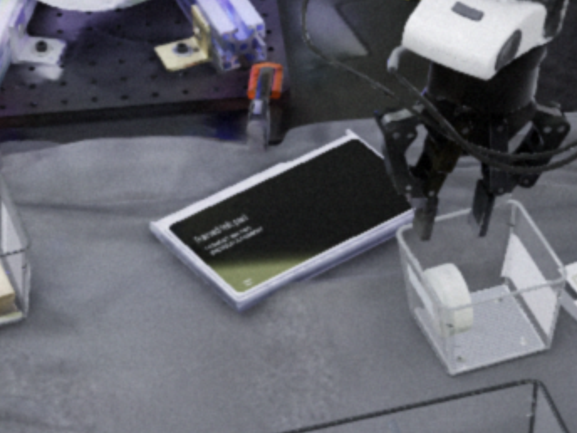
depth at point (123,161) (metres):
2.02
point (123,161) to point (166,286) dist (metres):
0.14
point (4,64) camera depth (metres):
2.11
camera depth of point (17,430) (metres):
1.81
